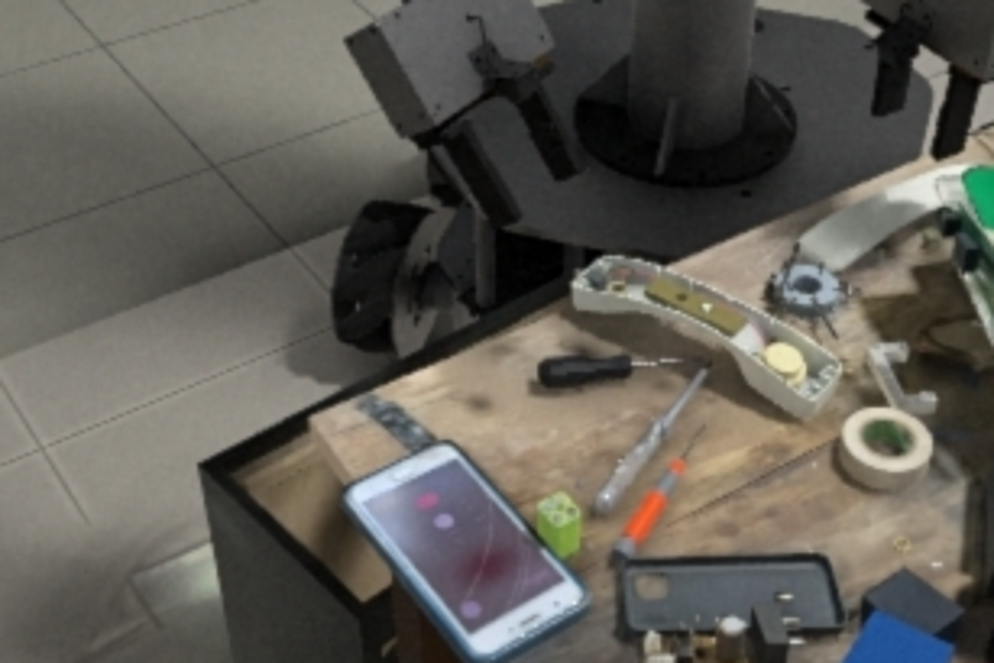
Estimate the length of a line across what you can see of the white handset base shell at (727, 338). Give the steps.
Physical size ≈ 21.1 cm
Opposite edges: (586, 269), (833, 391)
Size in the image = √((833 - 586)² + (391 - 269)²) = 275 px
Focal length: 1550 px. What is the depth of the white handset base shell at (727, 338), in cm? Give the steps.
Distance = focal length × physical size / size in the image = 1550 × 21.1 / 275 = 118.9 cm
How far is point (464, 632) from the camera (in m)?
0.918
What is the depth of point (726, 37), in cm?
160.4
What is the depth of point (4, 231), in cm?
206.4
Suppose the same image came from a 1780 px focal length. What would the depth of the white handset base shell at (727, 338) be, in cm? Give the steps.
Distance = focal length × physical size / size in the image = 1780 × 21.1 / 275 = 136.6 cm
